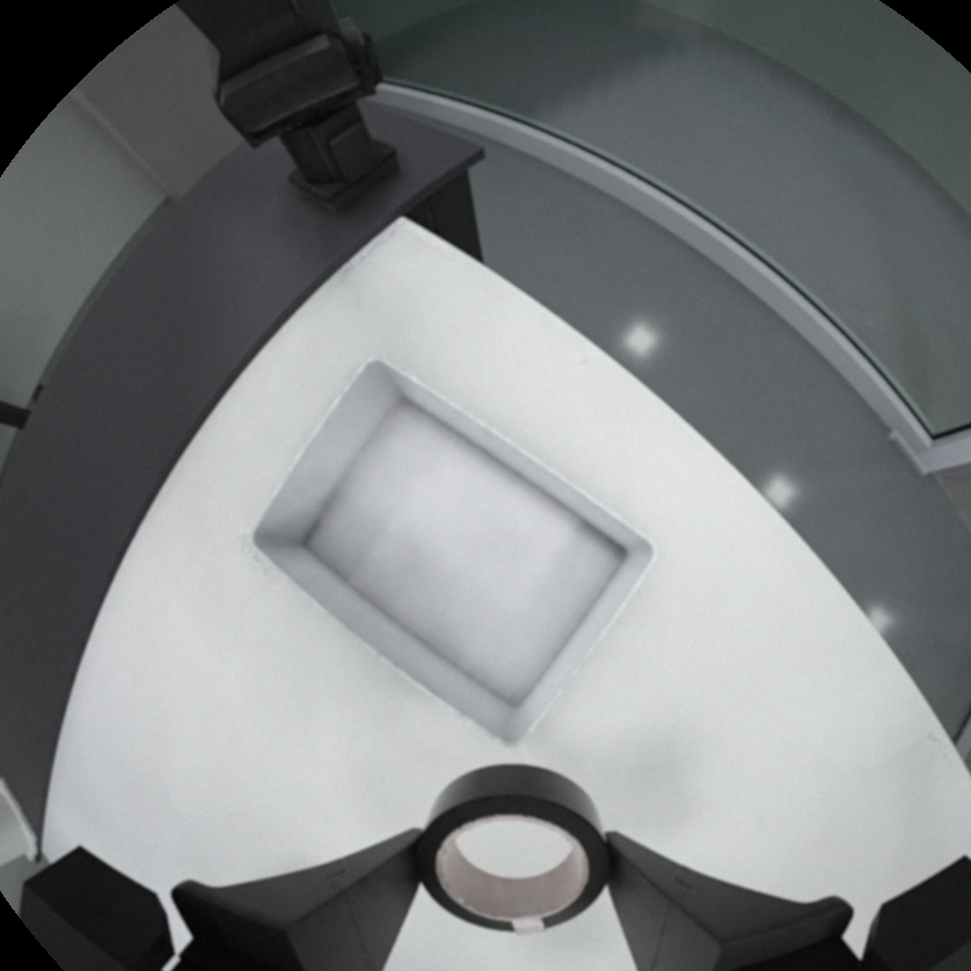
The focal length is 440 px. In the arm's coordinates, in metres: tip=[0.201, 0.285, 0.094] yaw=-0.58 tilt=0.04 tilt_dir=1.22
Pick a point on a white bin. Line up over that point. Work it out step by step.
White bin: at (498, 562)
Where the gripper would land: (526, 719)
Error right in the picture ~ -0.014 m
Error up in the picture ~ 0.085 m
Picture right, in the arm's axes = (cos(yaw), sin(yaw)) = (cos(-0.58), sin(-0.58)) = (0.836, -0.548)
Picture up, in the arm's axes = (-sin(yaw), cos(yaw)) = (0.548, 0.836)
Move = error right * picture right + error up * picture up = -0.014 * (0.836, -0.548) + 0.085 * (0.548, 0.836) = (0.035, 0.079) m
Target = tip + move = (0.201, 0.285) + (0.035, 0.079) = (0.236, 0.364) m
Distance to move = sqrt(0.035**2 + 0.079**2) = 0.086 m
Lined up to begin with (within 0.02 m)? 0.086 >= 0.02, so no
